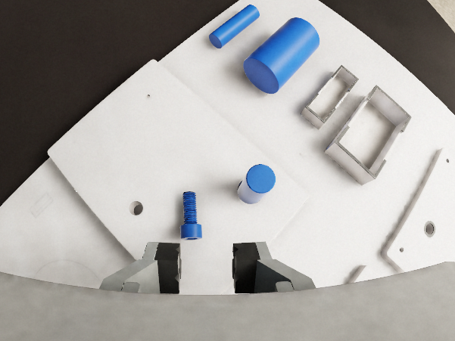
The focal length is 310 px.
Question: how wide the large blue battery near <284, 56> is?
Answer: 0.032m

Question: How far into the scene is the small blue fastener, counting from the camera?
Answer: 0.170m

Question: From this vantage point, how far off is the thin blue battery near <227, 32>?
Answer: 0.238m

Question: how far away is the thin blue battery near <227, 32> from the small blue fastener near <195, 229>
Answer: 0.153m

Question: How far does the camera sit from the large blue battery near <284, 56>?
Answer: 0.208m

Question: Report the depth value at the blue cylinder near <256, 189>.
Answer: 0.155m

